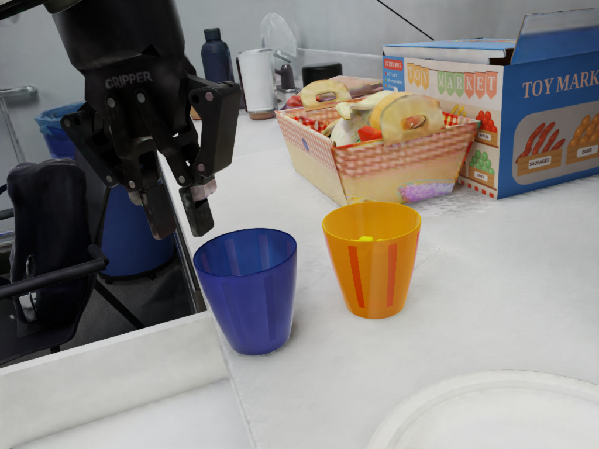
If I'm looking through this camera, how far away is the white tumbler @ x=255, y=73? Use m. Digits only. Answer: 1.150
Give me the range from the camera to the orange plastic cup @ x=373, y=294. Use m. Digits only. Answer: 0.381
How far from the camera would you say the dark blue bottle @ x=215, y=66 is? Use m. Digits only. Answer: 1.211
Estimate the camera's range to the checkered basket @ x=438, y=150. Use m. Digits only. Answer: 0.587
Now determine: the spot at pixel x=59, y=297 or the blue plastic cup @ x=247, y=307, which is farther from the camera? Answer: spot at pixel x=59, y=297
